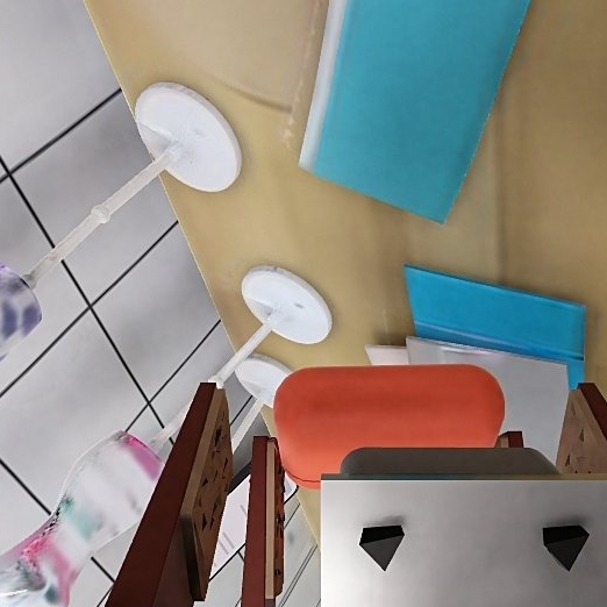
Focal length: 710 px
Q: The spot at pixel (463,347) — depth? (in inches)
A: 14.7 inches
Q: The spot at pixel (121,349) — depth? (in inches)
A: 19.1 inches
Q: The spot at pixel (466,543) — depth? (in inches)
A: 2.4 inches
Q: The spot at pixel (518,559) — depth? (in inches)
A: 2.4 inches
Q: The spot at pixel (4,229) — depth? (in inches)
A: 15.4 inches
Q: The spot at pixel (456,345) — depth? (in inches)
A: 14.8 inches
